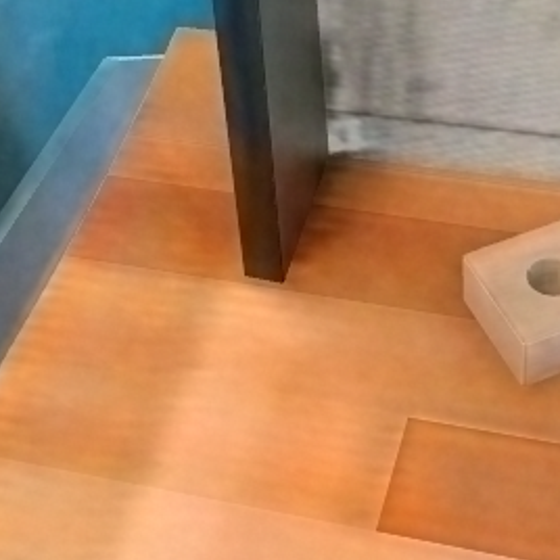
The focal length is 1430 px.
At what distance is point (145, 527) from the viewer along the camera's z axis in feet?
0.976

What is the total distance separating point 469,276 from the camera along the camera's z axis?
32.0 centimetres

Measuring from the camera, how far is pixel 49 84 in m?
0.477

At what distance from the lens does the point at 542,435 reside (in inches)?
11.96

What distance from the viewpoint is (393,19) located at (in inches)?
13.09

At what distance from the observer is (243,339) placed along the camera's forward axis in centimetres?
33.0

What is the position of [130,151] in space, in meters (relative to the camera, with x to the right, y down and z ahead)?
(-0.040, -0.034, 0.378)

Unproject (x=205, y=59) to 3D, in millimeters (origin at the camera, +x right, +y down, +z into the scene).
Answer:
(-21, -62, 402)

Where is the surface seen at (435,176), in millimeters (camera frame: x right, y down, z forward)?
(40, -26, 361)

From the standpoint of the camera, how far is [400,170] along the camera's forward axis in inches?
14.33

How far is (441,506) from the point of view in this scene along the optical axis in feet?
0.965

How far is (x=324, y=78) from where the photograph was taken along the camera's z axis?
351 millimetres
